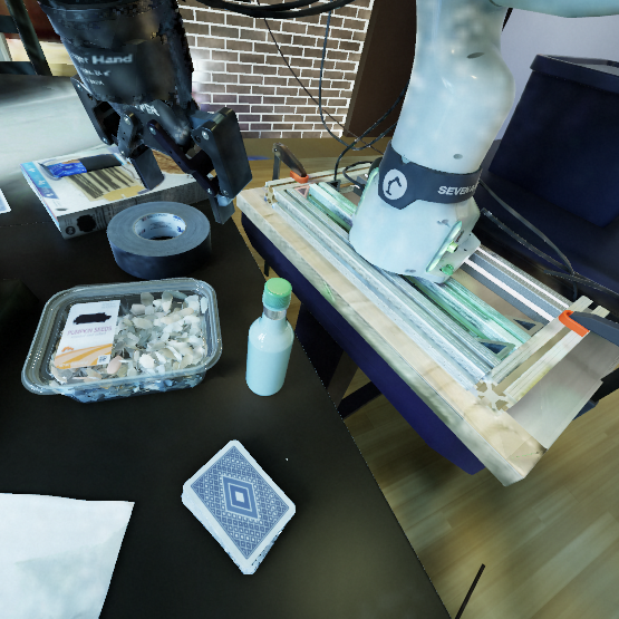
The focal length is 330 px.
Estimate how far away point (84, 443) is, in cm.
33.3
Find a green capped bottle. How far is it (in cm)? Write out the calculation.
Position in the image: (267, 355)
Opposite edges: (247, 348), (291, 352)
Span in pixels = sqrt((291 - 247)^2 + (352 - 348)^2) = 44 px
Real span ≈ 4.6 cm
Depth = focal length * real span / span in pixels = 330 * 4.6 / 44 = 34.5 cm
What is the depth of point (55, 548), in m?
0.272
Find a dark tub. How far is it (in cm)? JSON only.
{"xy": [554, 138], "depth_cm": 68.5}
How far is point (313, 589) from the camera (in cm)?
27.8
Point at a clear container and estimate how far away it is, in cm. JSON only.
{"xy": [63, 355], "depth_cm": 32.5}
